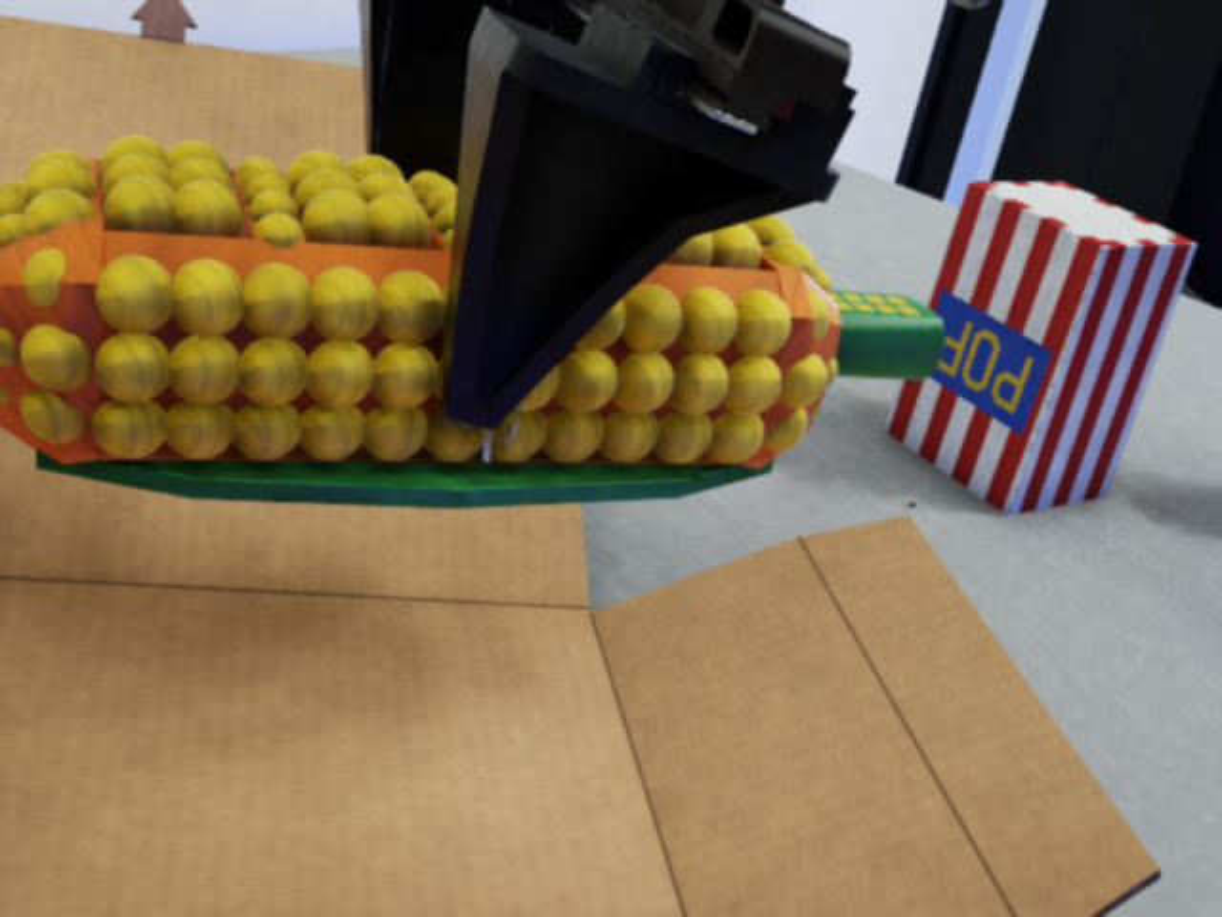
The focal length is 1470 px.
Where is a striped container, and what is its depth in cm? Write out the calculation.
Position in the image: (1014, 436)
Opposite edges: (981, 497), (1090, 193)
Span in the image = √((1090 - 981)² + (497 - 193)²) = 323 px
Physical span ≈ 11.5 cm
Depth = focal length × physical span / span in the image = 1470 × 11.5 / 323 = 52.3 cm
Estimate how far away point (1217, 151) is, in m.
1.67
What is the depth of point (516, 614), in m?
0.40
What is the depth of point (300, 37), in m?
0.92
